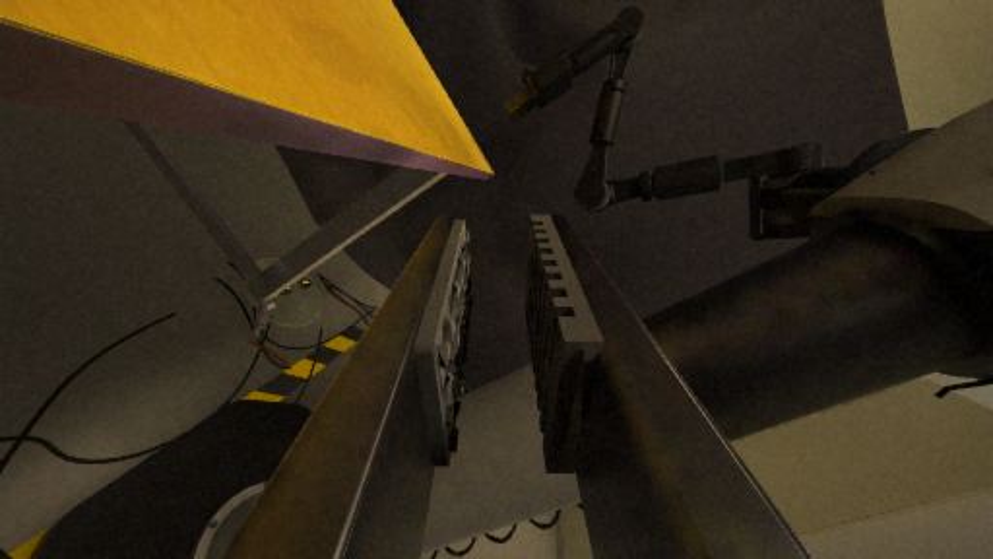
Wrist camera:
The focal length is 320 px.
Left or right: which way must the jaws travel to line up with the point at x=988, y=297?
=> Confirmed: right.
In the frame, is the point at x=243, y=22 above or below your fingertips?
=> In the frame, the point at x=243, y=22 is above the fingertips.
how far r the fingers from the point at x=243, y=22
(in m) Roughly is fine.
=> Around 0.18 m to the point at x=243, y=22.
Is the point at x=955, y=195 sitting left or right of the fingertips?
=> My answer: right.
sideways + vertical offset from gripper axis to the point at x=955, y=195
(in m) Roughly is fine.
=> Go 0.38 m right and 0.04 m down.
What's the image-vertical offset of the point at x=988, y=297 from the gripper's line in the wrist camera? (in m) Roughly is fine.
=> Moving 0.11 m down aligns it.
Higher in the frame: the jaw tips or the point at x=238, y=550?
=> The jaw tips are higher in the frame.
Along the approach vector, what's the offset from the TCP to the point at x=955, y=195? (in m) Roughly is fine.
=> 0.20 m from the fingertips.
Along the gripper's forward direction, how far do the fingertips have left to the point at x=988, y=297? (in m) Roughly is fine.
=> 0.14 m or so.
